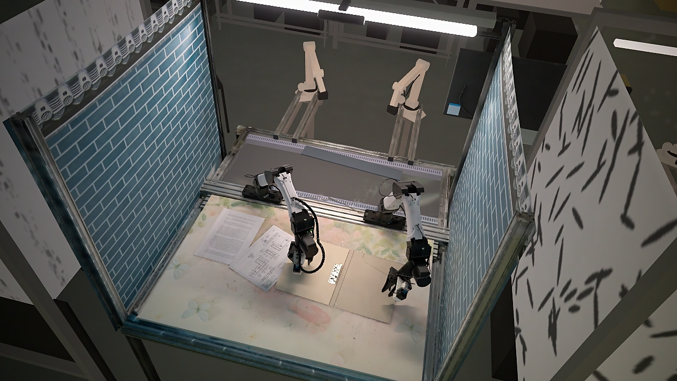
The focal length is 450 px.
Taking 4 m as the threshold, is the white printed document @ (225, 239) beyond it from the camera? No.
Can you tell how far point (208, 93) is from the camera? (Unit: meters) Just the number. 2.14
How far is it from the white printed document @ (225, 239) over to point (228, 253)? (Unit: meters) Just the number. 0.08
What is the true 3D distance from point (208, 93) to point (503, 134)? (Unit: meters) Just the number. 1.38
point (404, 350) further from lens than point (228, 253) No.
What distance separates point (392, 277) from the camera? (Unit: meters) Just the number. 1.77
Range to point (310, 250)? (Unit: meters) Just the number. 1.76
